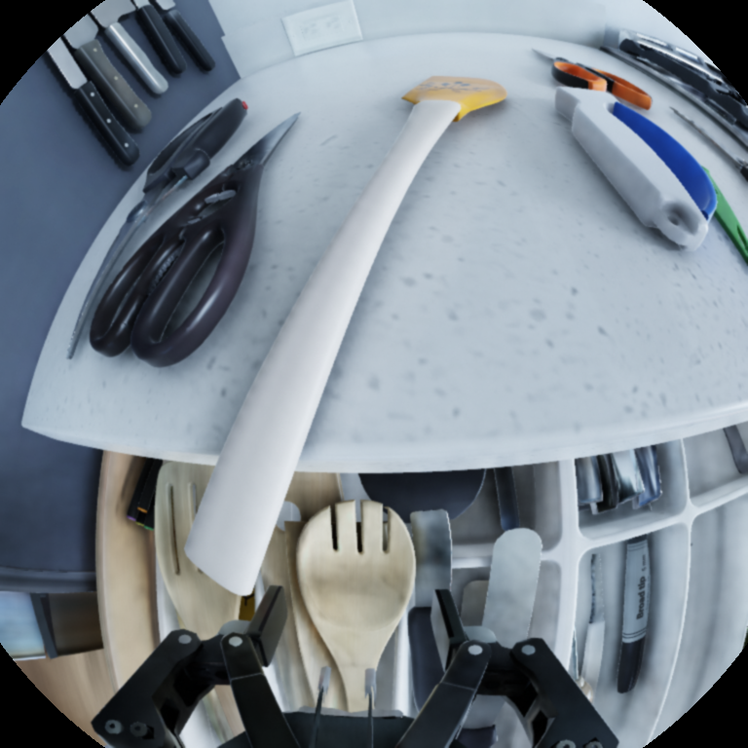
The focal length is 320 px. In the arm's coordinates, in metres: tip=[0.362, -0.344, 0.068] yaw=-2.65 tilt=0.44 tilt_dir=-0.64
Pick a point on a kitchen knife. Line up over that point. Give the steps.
Kitchen knife: at (123, 151)
Going straight down, the gripper lands at: (365, 589)
Error right in the image ≈ -0.213 m
Error up in the image ≈ 0.318 m
Image right, in the arm's axes = (cos(yaw), sin(yaw)) = (cos(-2.65), sin(-2.65)) = (-0.882, -0.472)
Image up, in the arm's axes = (-sin(yaw), cos(yaw)) = (0.472, -0.882)
Move = error right × image right + error up × image up = -0.213 × (-0.882, -0.472) + 0.318 × (0.472, -0.882) = (0.338, -0.180) m
Goal = tip + move = (0.362, -0.344) + (0.338, -0.180) = (0.700, -0.524) m
Distance to move = √(0.338² + (-0.180)²) = 0.383 m
Lined up already (within 0.02 m)? 0.383 ≥ 0.02, so no
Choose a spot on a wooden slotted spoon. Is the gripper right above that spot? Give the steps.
Wooden slotted spoon: at (376, 589)
Going straight down, the gripper lands at: (365, 589)
Error right in the image ≈ 0.006 m
Error up in the image ≈ 0.000 m
Image right, in the arm's axes = (cos(yaw), sin(yaw)) = (cos(-2.65), sin(-2.65)) = (-0.882, -0.472)
Image up, in the arm's axes = (-sin(yaw), cos(yaw)) = (0.472, -0.882)
Move = error right × image right + error up × image up = 0.006 × (-0.882, -0.472) + 0.000 × (0.472, -0.882) = (-0.005, -0.003) m
Goal = tip + move = (0.362, -0.344) + (-0.005, -0.003) = (0.357, -0.347) m
Distance to move = √((-0.005)² + (-0.003)²) = 0.006 m
Lined up (within 0.02 m)? 0.006 < 0.02, so yes
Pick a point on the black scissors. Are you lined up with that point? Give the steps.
Black scissors: at (224, 123)
Going straight down, the gripper lands at: (365, 589)
Error right in the image ≈ -0.085 m
Error up in the image ≈ 0.287 m
Image right, in the arm's axes = (cos(yaw), sin(yaw)) = (cos(-2.65), sin(-2.65)) = (-0.882, -0.472)
Image up, in the arm's axes = (-sin(yaw), cos(yaw)) = (0.472, -0.882)
Move = error right × image right + error up × image up = -0.085 × (-0.882, -0.472) + 0.287 × (0.472, -0.882) = (0.210, -0.213) m
Goal = tip + move = (0.362, -0.344) + (0.210, -0.213) = (0.572, -0.557) m
Distance to move = √(0.210² + (-0.213)²) = 0.299 m
Lined up (within 0.02 m)? 0.299 ≥ 0.02, so no
